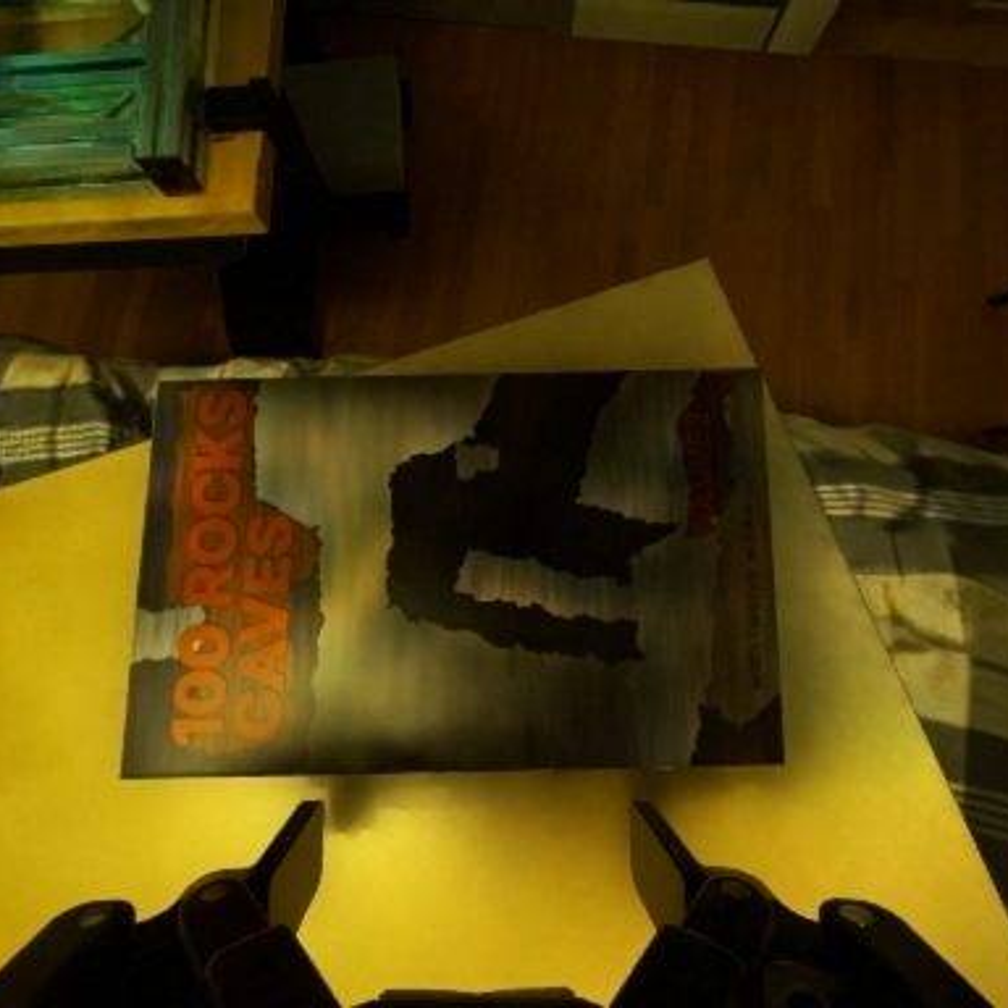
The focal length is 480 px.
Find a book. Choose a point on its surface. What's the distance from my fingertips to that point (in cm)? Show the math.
Where the fingertips would meet: pixel (477, 809), depth ~ 14.7 cm
Book: pixel (384, 536), depth ~ 12.9 cm
Ahead = object depth - fingertip depth = 12.9 - 14.7 = -1.8 cm
Right of the fingertips ~ -2.5 cm
Down from the fingertips ~ -8.5 cm
Straight-line distance = sqrt(ahead**2 + right**2 + down**2) = sqrt((-1.8)**2 + (-2.5)**2 + (-8.5)**2) = 9.0 cm
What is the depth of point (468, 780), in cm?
14.8
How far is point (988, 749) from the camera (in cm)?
52.0
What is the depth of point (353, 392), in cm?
13.5
